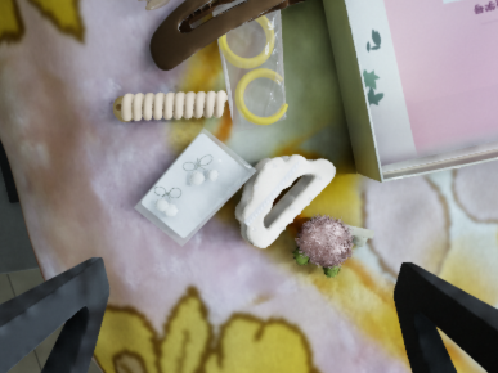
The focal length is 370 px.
Question: To get my fingers lined up with the beige coil hair tie at column 185, row 107, which way and how far do I move sideways? Round it.
Answer: 4 centimeters to the left

Question: Give the sideways, vertical and forward/back distances from the fingertips to the brown oval hair clip at column 183, row 44. Round it.
Answer: 4 centimeters to the left, then 5 centimeters up, then 16 centimeters forward

Question: how much distance between gripper fingers and the earring card
Round it.
Answer: 14 centimeters

Question: Ignoring left-right and up-down, how far ahead of the fingers along the gripper's pointing direction is the pink fluffy hair clip at column 332, row 239? Round it.
Answer: 12 centimeters

Question: At what distance from the camera does the beige coil hair tie at column 185, row 107 appear? Round it.
Answer: 24 centimeters

Question: To center the gripper on the pink fluffy hair clip at column 332, row 239, go left or right?
Answer: right

